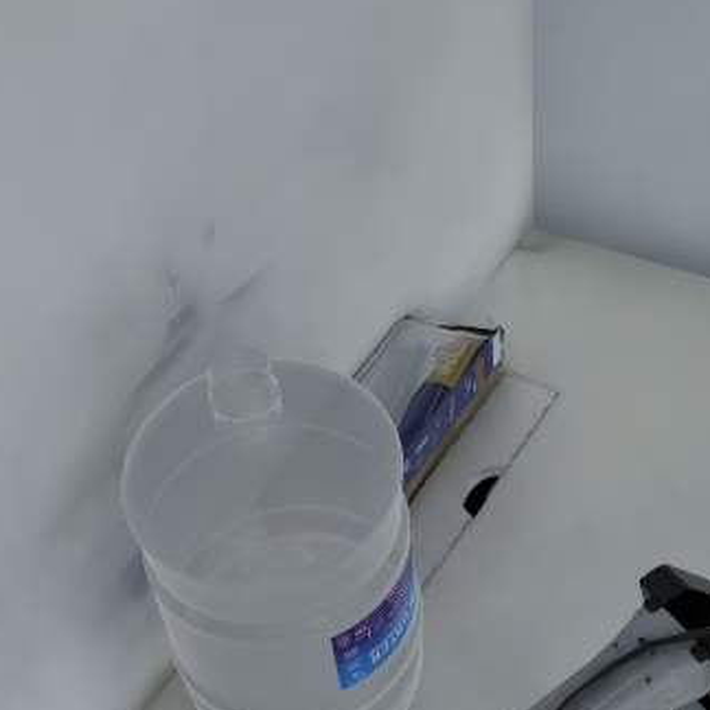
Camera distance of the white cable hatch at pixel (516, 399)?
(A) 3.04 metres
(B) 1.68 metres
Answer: (B) 1.68 metres
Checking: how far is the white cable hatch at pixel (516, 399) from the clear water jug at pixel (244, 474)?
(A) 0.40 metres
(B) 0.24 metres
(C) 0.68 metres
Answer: (C) 0.68 metres
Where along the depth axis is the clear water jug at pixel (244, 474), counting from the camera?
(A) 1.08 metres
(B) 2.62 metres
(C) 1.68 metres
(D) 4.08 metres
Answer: (A) 1.08 metres
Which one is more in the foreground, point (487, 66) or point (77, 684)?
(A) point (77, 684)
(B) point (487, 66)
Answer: (A) point (77, 684)
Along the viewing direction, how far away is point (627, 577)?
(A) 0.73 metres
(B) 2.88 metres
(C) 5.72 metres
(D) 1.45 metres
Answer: (D) 1.45 metres
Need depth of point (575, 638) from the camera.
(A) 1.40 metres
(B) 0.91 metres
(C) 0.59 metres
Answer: (A) 1.40 metres
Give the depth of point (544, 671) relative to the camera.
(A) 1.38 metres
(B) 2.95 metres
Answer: (A) 1.38 metres
